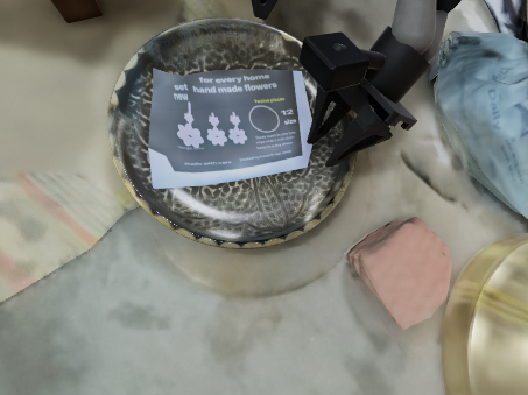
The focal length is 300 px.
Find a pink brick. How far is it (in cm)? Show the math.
Position in the image: (402, 253)
Edges: (377, 228), (439, 307)
Size in the image = √((439 - 377)² + (307 - 228)²) = 100 px
Actual size ≈ 12.5 cm
Depth = focal length · actual size / size in the image = 300 · 12.5 / 100 = 37.5 cm
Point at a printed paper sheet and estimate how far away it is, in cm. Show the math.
Position in the image: (254, 125)
Edges: (230, 69), (230, 181)
Size in the image = 181 - 69 = 112 px
Actual size ≈ 14.2 cm
Depth = focal length · actual size / size in the image = 300 · 14.2 / 112 = 38.0 cm
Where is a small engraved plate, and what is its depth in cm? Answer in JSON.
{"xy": [253, 211], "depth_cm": 35.9}
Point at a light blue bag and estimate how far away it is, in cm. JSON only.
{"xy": [515, 113], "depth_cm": 40.1}
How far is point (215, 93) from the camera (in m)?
0.367
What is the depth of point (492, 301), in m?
0.384
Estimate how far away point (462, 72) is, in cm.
42.2
